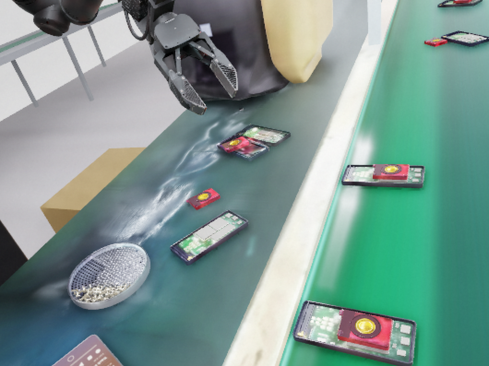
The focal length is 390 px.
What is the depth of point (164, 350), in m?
0.424
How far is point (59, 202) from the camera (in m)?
1.734
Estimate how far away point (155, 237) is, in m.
0.601
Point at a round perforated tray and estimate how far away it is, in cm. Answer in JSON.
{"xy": [125, 261], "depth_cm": 56.0}
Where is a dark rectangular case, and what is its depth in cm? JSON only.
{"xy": [254, 149], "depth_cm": 73.8}
